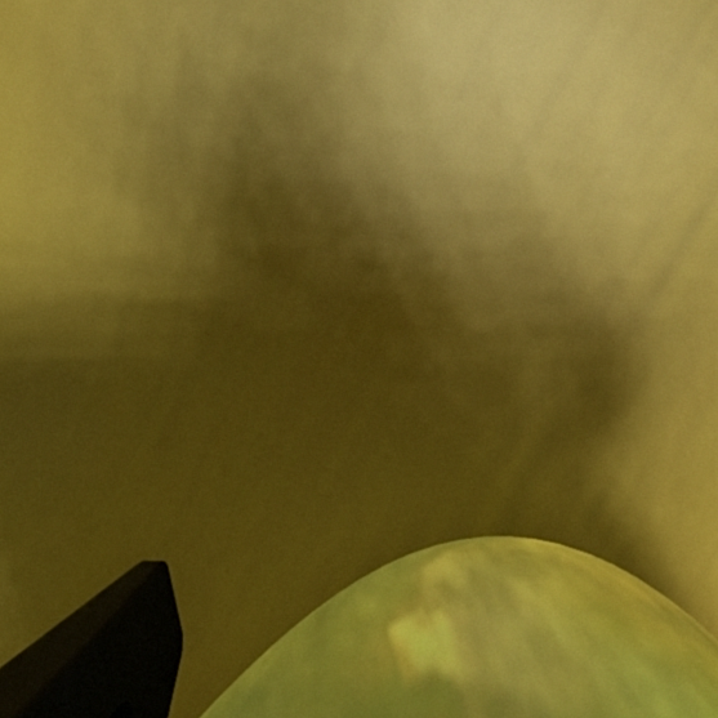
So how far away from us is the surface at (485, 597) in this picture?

It's about 3.9 inches away.

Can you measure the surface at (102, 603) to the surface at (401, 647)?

Looks like 1.2 inches.

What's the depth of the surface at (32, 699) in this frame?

Approximately 3.2 inches.

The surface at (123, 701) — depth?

Around 3.9 inches.

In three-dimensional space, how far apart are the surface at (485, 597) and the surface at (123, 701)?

It comes to 1.5 inches.

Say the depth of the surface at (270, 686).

Somewhere near 4.2 inches.

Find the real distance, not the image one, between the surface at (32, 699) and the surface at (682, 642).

It's about 2.6 inches.

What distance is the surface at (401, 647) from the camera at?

Roughly 3.8 inches from the viewpoint.

